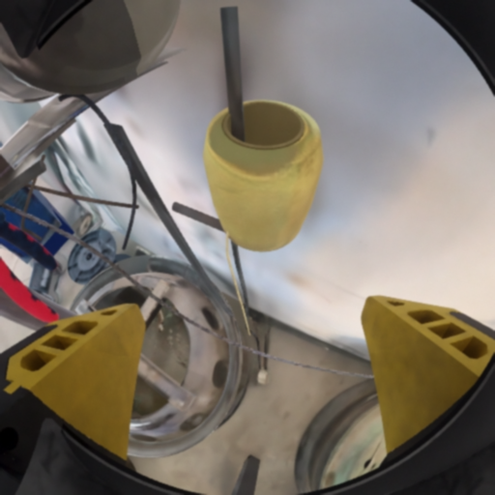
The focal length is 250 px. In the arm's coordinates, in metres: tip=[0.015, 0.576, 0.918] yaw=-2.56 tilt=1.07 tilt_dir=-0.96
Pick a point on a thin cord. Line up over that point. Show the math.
Thin cord: pixel (229, 341)
Going straight down, the gripper lands at: (269, 375)
Error right in the image ≈ -0.048 m
Error up in the image ≈ 0.032 m
Image right, in the arm's axes = (cos(yaw), sin(yaw)) = (cos(-2.56), sin(-2.56)) = (-0.836, -0.549)
Image up, in the arm's axes = (-sin(yaw), cos(yaw)) = (0.549, -0.836)
Move = error right × image right + error up × image up = -0.048 × (-0.836, -0.549) + 0.032 × (0.549, -0.836) = (0.058, 0.000) m
Goal = tip + move = (0.015, 0.576) + (0.058, 0.000) = (0.073, 0.576) m
Distance to move = √(0.058² + 0.000²) = 0.058 m
Lined up before moving (within 0.02 m)? 0.058 ≥ 0.02, so no
